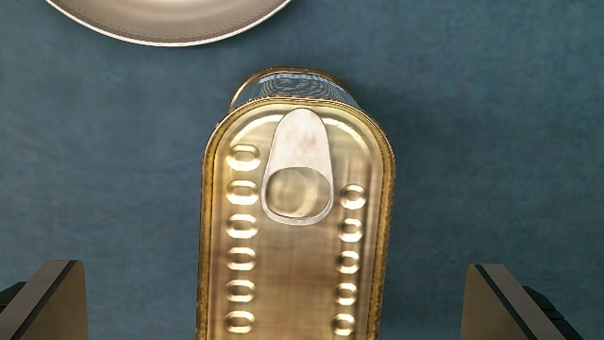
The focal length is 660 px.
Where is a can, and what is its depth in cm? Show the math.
Position in the image: (297, 132)
Edge pixels: (200, 201), (392, 208)
Size in the image = sqrt((392 - 200)^2 + (208 - 201)^2) = 192 px
Physical size ≈ 5.4 cm
Distance from the camera = focal length * physical size / size in the image = 660 * 5.4 / 192 = 18.6 cm
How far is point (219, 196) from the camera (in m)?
0.185
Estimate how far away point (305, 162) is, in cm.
18.2
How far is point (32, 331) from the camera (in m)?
0.114
